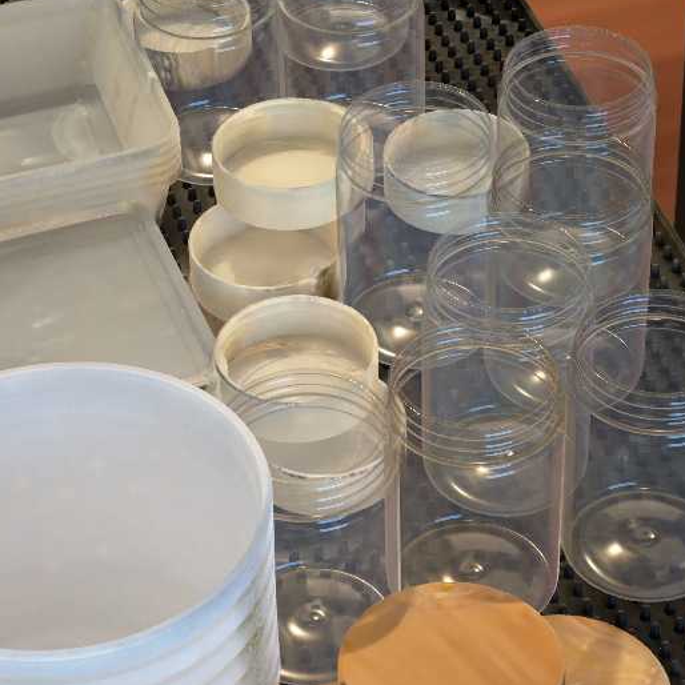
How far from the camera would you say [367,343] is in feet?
3.242

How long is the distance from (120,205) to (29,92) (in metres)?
0.112

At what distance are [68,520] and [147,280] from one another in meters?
0.231

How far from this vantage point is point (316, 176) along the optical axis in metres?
1.048

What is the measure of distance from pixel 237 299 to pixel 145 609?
0.694 feet

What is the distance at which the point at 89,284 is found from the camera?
101.8 centimetres

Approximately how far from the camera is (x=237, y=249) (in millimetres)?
1047

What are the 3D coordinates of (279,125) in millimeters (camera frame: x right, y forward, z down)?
(-26, 1066, -88)

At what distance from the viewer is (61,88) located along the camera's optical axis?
1.140m

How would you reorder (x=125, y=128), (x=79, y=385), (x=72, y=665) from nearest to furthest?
(x=72, y=665) < (x=79, y=385) < (x=125, y=128)

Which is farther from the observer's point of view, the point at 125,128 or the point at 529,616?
the point at 125,128

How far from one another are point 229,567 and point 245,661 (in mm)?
55

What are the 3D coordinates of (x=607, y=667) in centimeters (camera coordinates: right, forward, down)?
(8.9, 88.2, 10.9)

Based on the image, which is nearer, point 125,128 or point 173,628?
point 173,628

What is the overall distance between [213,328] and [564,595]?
181 millimetres

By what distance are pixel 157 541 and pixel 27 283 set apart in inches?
9.61

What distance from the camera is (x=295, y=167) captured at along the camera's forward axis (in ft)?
3.455

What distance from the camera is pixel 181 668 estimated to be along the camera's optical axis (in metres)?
0.702

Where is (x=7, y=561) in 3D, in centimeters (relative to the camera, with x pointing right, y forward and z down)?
(-10.3, 80.7, 6.8)

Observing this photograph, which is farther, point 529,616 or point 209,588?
point 529,616

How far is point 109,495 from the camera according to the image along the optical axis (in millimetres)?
795

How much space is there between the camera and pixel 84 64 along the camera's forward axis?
1.139 metres

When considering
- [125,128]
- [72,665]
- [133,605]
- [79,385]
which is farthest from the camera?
[125,128]
